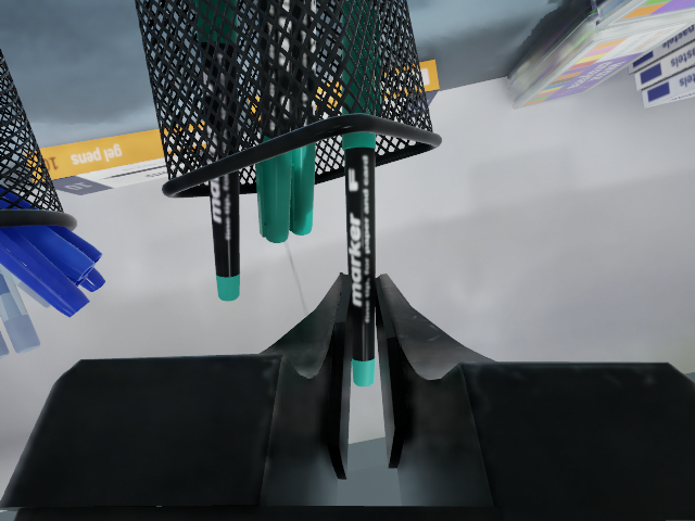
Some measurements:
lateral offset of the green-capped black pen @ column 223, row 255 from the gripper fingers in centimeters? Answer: left by 5.2
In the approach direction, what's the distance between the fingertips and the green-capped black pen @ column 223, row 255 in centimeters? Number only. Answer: 0.6
